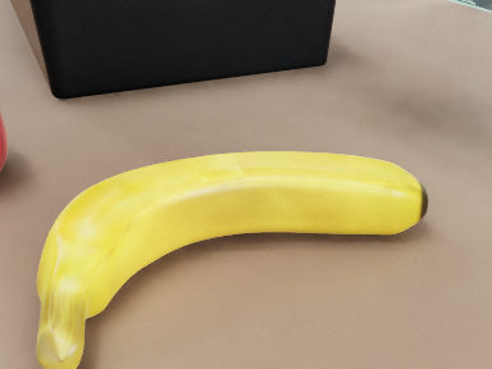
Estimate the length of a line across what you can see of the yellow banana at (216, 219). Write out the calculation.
True size ≈ 16.5 cm
Edge pixels: (38, 295), (367, 157)
Size in pixels = √((367 - 38)² + (295 - 157)²) = 357 px
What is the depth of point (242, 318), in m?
0.274
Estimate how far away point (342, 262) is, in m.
0.311
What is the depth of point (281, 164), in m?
0.313
